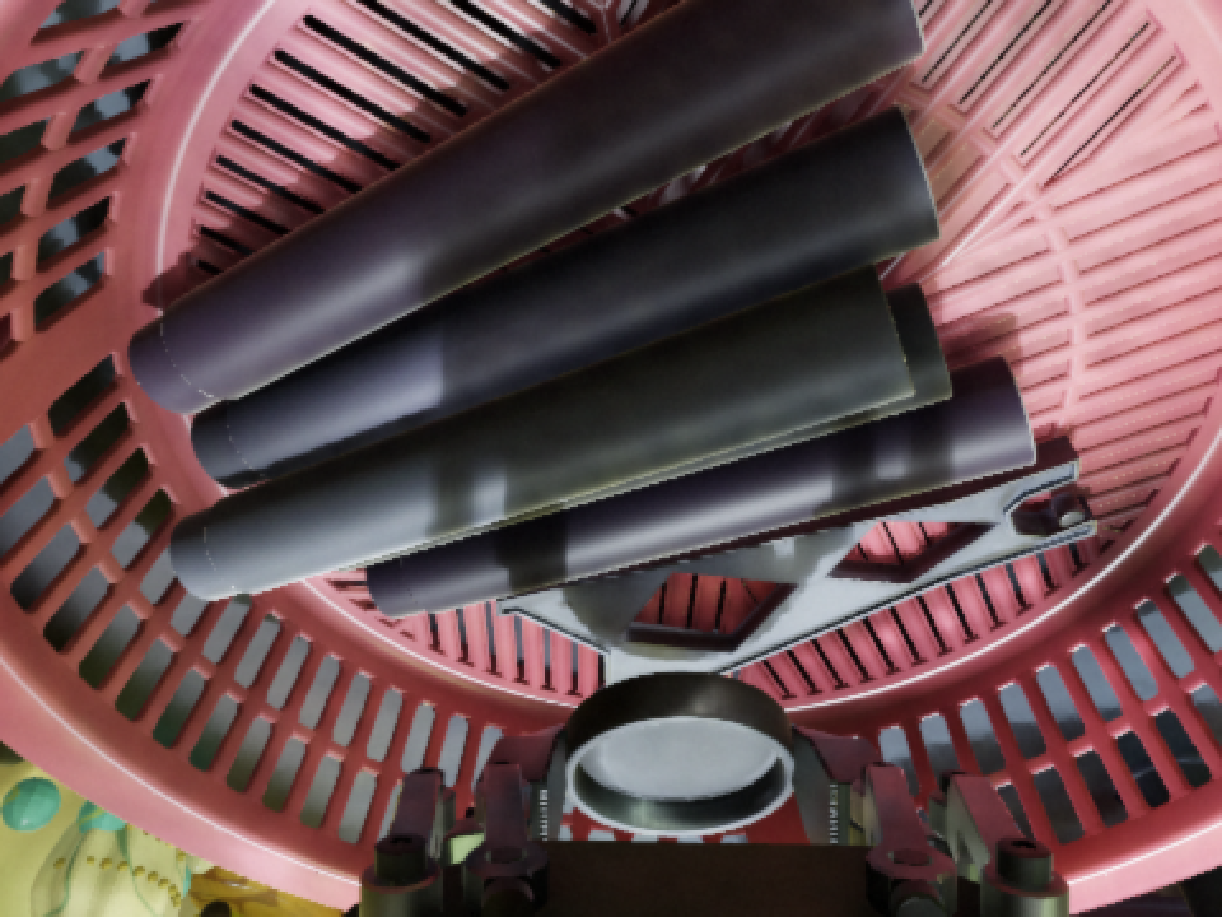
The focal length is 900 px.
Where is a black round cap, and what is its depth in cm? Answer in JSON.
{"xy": [693, 762], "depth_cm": 22.2}
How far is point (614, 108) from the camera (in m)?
0.140
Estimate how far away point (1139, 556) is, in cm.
23.4
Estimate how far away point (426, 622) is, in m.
0.264
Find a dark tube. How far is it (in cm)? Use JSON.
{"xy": [184, 365], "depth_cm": 17.4}
